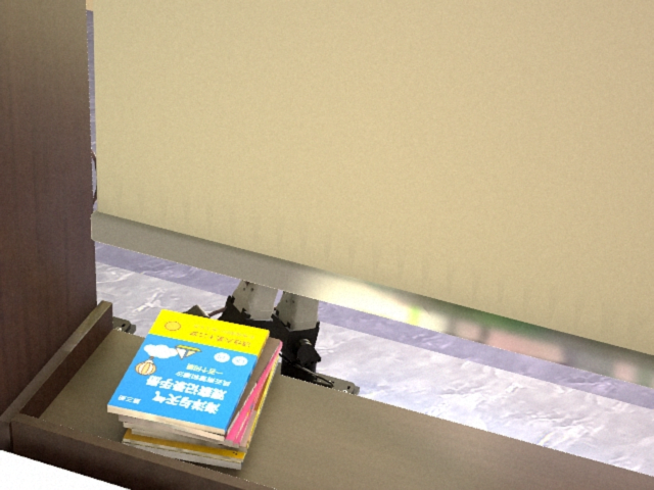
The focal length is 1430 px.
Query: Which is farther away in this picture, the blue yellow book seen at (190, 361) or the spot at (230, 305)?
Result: the spot at (230, 305)
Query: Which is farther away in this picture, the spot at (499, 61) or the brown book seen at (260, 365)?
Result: the brown book seen at (260, 365)
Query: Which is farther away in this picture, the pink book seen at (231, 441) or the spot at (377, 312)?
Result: the pink book seen at (231, 441)
